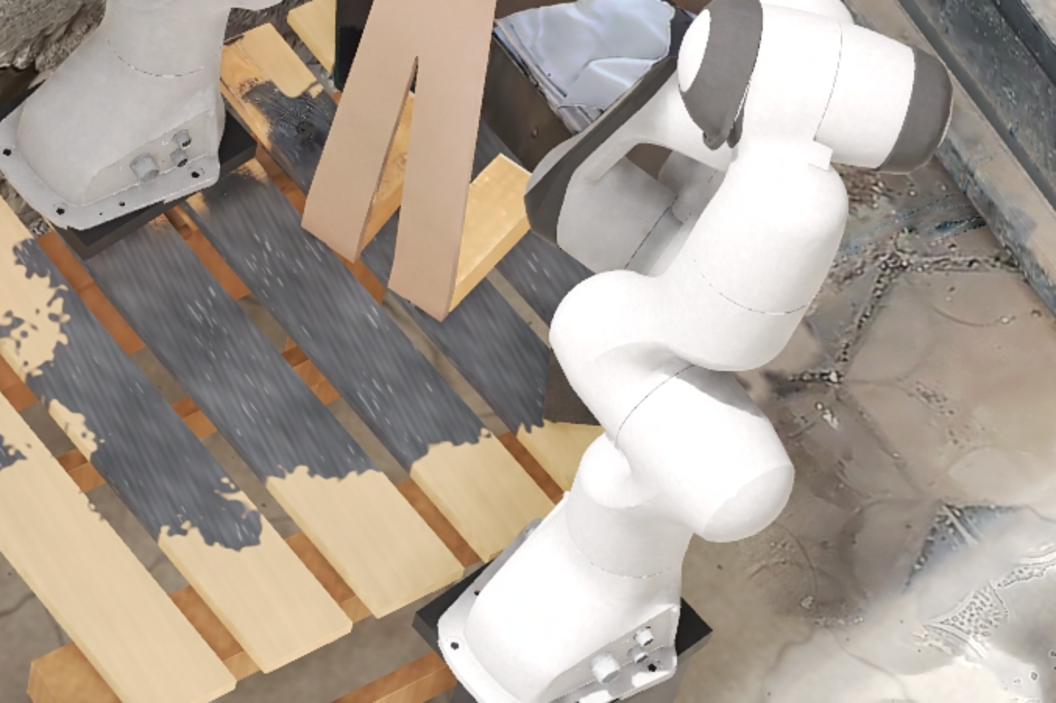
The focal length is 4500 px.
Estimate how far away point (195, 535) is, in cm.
400.2
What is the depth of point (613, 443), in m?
3.790
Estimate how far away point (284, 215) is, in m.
4.212
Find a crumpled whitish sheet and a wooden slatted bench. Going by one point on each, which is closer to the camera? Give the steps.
Crumpled whitish sheet: at (574, 61), depth ≈ 457.9 cm
Wooden slatted bench: at (7, 292), depth ≈ 411.6 cm
Depths: 411.6 < 457.9
Answer: wooden slatted bench
